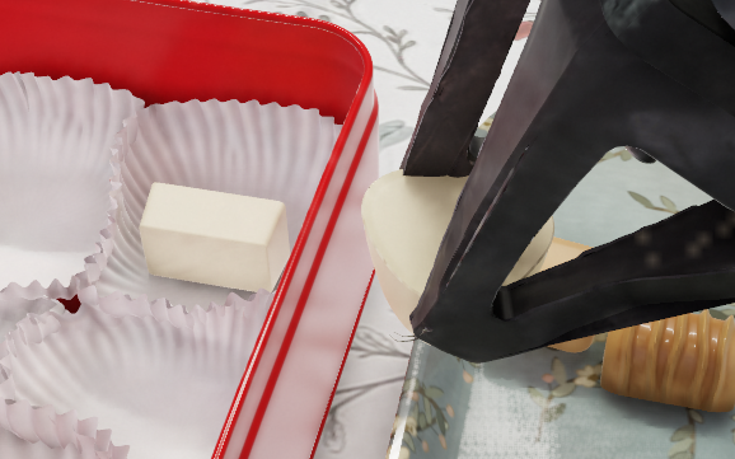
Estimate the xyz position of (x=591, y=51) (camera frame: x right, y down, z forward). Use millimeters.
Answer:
(29, -23, 197)

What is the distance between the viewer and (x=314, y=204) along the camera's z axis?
327mm

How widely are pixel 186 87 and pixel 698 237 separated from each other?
0.636 ft

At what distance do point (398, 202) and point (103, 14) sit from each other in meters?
0.145

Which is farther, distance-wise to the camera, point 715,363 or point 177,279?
point 177,279

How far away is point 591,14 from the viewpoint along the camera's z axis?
7.80 inches

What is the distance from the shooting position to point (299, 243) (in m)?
0.318

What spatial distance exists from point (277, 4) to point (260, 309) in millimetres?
155

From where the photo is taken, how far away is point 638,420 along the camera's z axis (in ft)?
1.157

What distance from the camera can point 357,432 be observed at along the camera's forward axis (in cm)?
35.9

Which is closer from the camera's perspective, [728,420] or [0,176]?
[728,420]

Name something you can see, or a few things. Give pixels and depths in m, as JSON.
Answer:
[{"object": "white rectangular chocolate", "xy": [191, 230], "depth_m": 0.375}]

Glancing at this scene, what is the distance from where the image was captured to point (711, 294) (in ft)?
0.790

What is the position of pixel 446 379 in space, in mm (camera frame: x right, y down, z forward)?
(18, 35, 354)

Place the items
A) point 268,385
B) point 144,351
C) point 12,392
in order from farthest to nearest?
point 144,351, point 12,392, point 268,385

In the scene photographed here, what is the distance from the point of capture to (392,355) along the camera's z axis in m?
0.376

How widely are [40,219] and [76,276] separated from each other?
0.049 m

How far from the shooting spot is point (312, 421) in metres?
0.347
